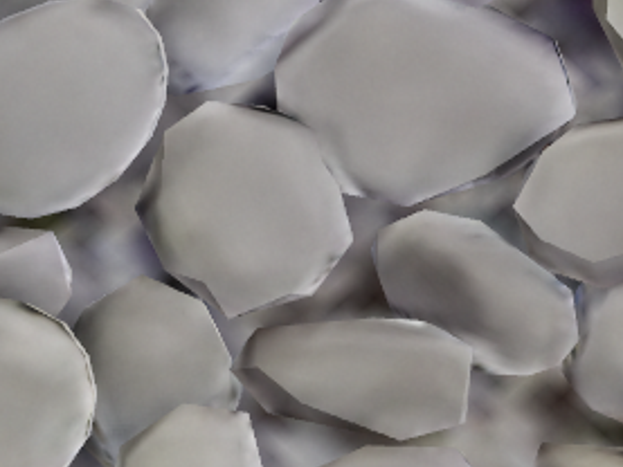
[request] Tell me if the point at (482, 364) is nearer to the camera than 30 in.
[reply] Yep
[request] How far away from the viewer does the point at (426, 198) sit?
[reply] Estimated at 20.8 in.
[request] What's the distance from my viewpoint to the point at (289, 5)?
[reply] Looks like 21.3 in.
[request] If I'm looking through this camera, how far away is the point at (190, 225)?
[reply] 20.1 in from the camera.
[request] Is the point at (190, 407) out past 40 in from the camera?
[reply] Nope
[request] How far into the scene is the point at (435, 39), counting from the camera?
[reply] I'd estimate 21.2 in.
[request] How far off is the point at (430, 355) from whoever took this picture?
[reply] Roughly 19.9 in from the viewpoint.
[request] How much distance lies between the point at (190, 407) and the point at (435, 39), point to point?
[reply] They're about 2.8 in apart.
